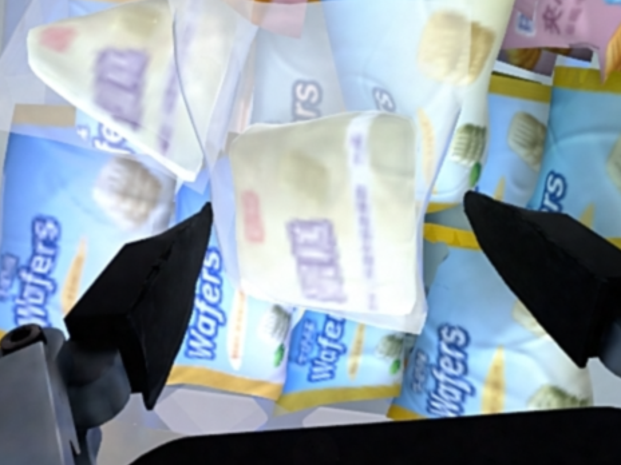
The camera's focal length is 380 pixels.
The real-world distance between the packaged snack located at (359, 108) and the point at (242, 380) is approximately fifteen centimetres.
The actual distance between the bagged bun located at (102, 86) and the point at (576, 111) is close to nineteen centimetres.
Measured from the camera, the bagged bun located at (102, 86) is twelve centimetres away.
Measured from the camera, the closer of the packaged snack located at (359, 108) and the point at (576, 111) is the packaged snack located at (359, 108).
From the lens, the point at (565, 250) is about seven centimetres away.
Relative to the camera, the point at (222, 309) sits at a depth of seventeen centimetres.
The estimated depth of the point at (494, 305) from the camera is fifteen centimetres.
